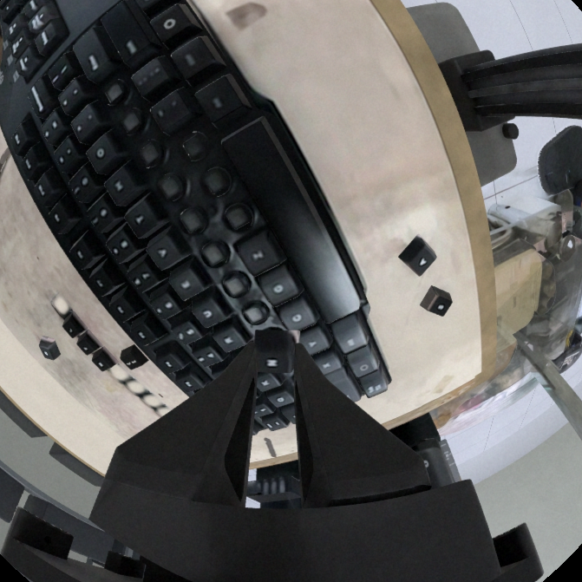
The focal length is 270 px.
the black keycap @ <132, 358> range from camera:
17.1 centimetres
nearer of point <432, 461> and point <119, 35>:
Point <119, 35>
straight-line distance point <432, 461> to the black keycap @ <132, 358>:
50.9 centimetres
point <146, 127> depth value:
9.5 centimetres
